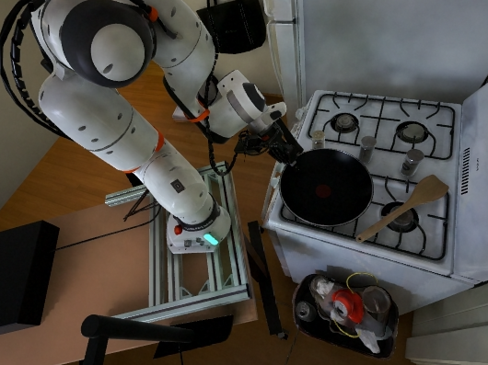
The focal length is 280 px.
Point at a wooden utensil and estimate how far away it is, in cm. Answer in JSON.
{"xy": [433, 192], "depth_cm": 80.0}
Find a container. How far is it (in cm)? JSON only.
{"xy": [374, 321], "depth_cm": 94.5}
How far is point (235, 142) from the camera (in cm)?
233.2
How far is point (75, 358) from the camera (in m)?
0.867
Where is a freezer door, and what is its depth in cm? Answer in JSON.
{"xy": [283, 14], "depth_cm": 101.3}
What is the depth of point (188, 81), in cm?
53.3
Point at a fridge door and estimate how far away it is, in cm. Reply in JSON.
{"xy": [284, 47], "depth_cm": 113.1}
